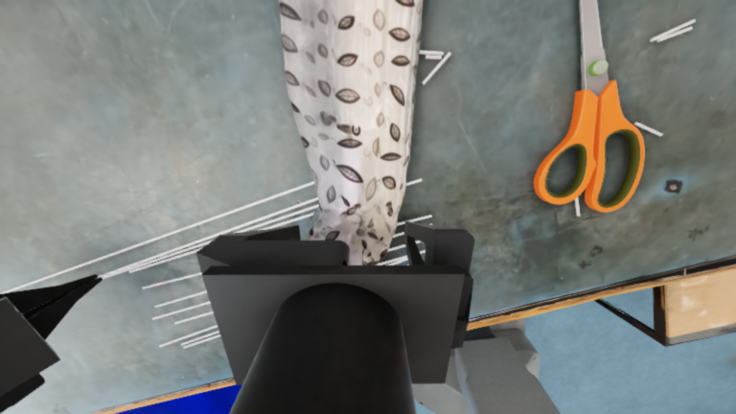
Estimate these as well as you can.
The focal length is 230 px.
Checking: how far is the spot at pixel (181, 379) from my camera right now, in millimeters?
291 mm or so.

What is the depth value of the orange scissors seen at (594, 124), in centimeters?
Depth: 17.9 cm.

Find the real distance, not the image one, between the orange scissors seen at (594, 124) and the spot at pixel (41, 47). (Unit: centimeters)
I get 44.4 cm.

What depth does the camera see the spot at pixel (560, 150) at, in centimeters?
I'd estimate 18.7 cm.

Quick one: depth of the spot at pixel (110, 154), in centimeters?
Estimated at 21.3 cm.

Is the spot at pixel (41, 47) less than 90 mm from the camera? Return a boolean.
false

